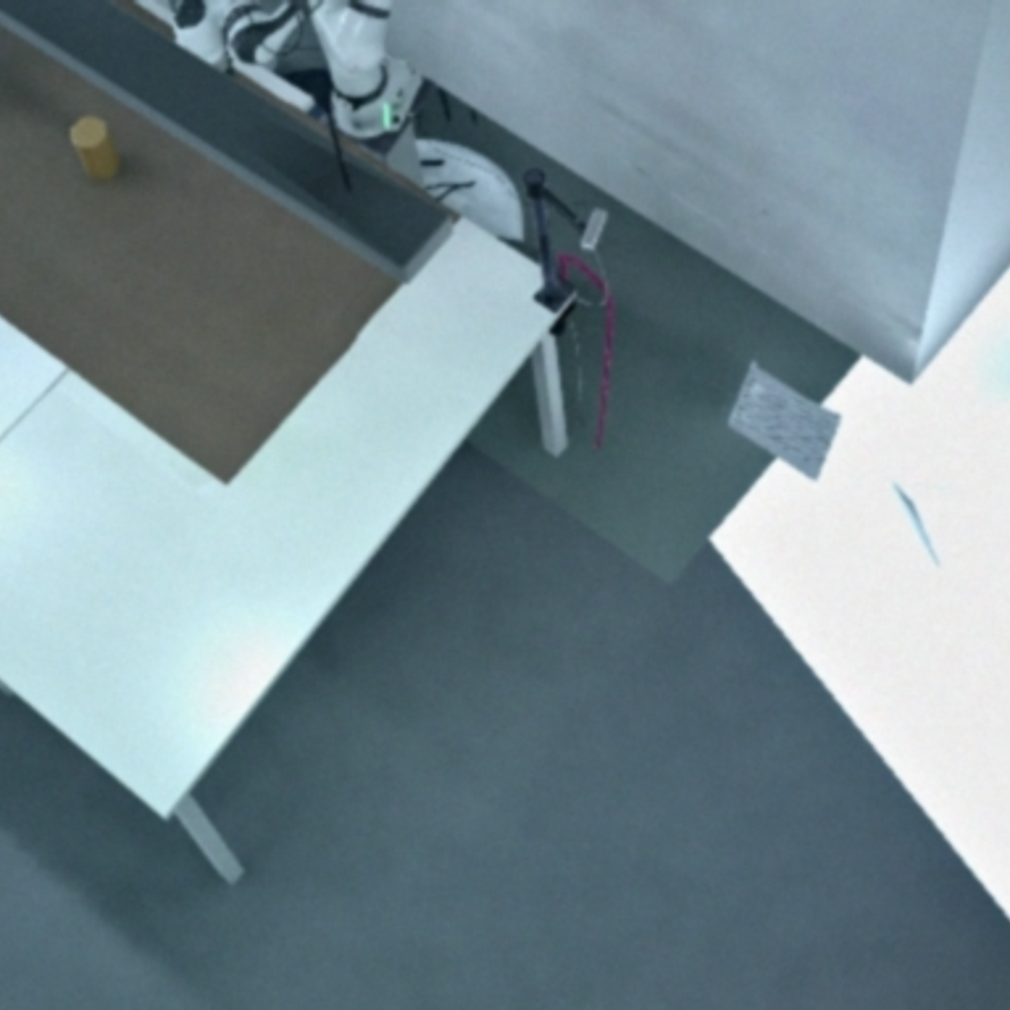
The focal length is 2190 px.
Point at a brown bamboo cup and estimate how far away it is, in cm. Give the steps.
Location: (93, 159)
Edges: (83, 118), (109, 178)
Span in the image = sqrt((109 - 83)**2 + (178 - 118)**2) = 65 px
True span ~ 15.1 cm
Depth = focal length * true span / span in the image = 2190 * 15.1 / 65 = 508.8 cm
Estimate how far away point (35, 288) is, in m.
4.849
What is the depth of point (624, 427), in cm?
535.4
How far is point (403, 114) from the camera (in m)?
5.014
